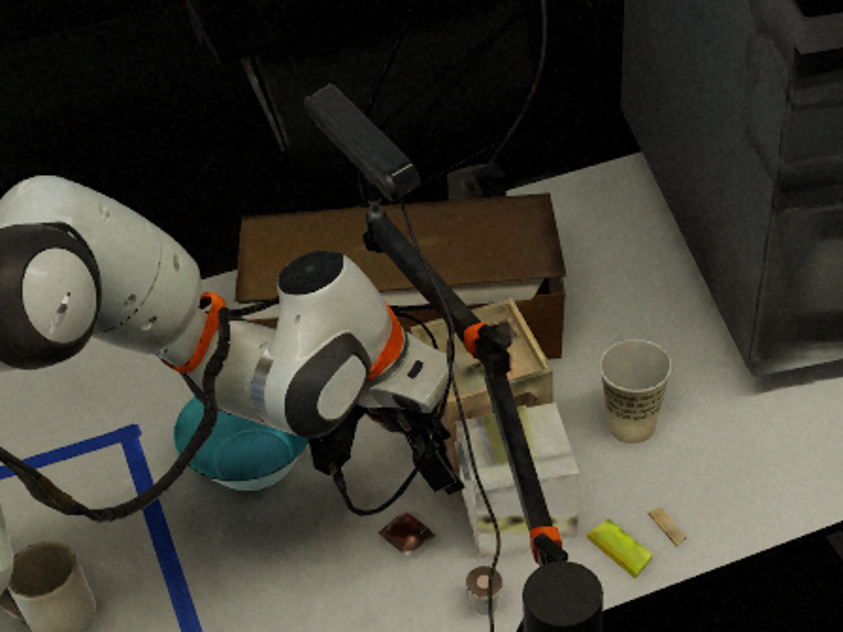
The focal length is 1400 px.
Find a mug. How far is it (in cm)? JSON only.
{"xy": [48, 598], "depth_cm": 157.7}
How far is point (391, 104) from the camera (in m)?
2.663
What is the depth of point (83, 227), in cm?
110.1
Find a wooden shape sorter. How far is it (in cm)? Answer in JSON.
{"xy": [536, 387], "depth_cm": 173.7}
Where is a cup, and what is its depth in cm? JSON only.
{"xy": [628, 363], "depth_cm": 181.6}
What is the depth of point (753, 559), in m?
1.735
